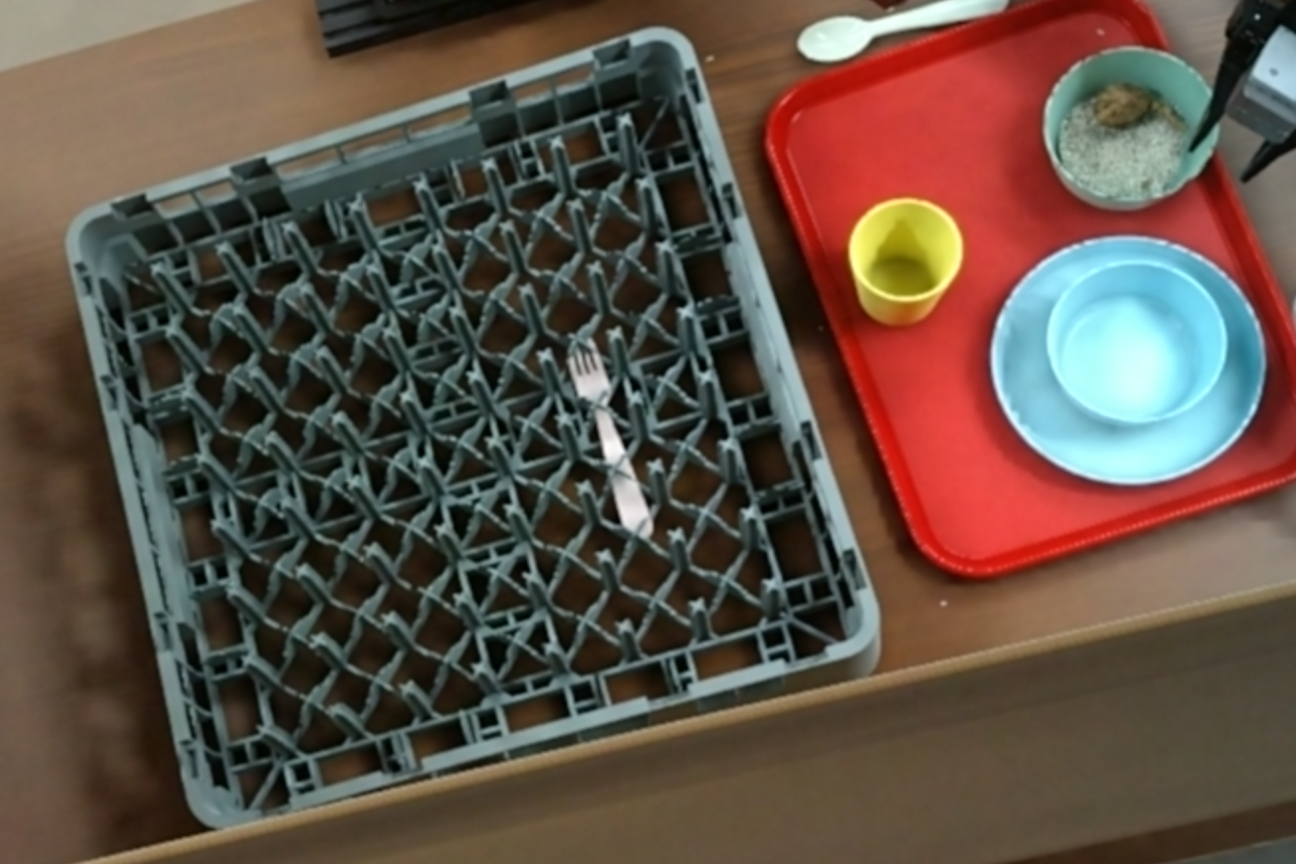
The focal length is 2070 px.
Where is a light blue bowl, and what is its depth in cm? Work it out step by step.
Position in the image: (1160, 357)
Endpoints: (1110, 263), (1162, 420)
Apparent size = √((1162 - 1110)² + (420 - 263)²) = 165 px
Physical size ≈ 11.7 cm
Distance = focal length · physical size / apparent size = 2070 · 11.7 / 165 = 146.8 cm
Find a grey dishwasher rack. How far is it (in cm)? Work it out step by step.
Position in the image: (147, 482)
Endpoints: (124, 502), (788, 346)
Apparent size = √((788 - 124)² + (502 - 346)²) = 682 px
Physical size ≈ 50.1 cm
Distance = focal length · physical size / apparent size = 2070 · 50.1 / 682 = 152.1 cm
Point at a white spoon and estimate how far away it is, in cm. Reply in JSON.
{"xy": [839, 30], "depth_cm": 160.5}
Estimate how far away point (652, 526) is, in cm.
154.1
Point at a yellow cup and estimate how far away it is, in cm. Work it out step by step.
Position in the image: (914, 246)
Endpoints: (905, 200), (905, 324)
Apparent size = 324 - 200 = 124 px
Physical size ≈ 9.4 cm
Distance = focal length · physical size / apparent size = 2070 · 9.4 / 124 = 156.9 cm
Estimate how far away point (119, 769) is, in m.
1.57
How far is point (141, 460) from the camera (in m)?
1.56
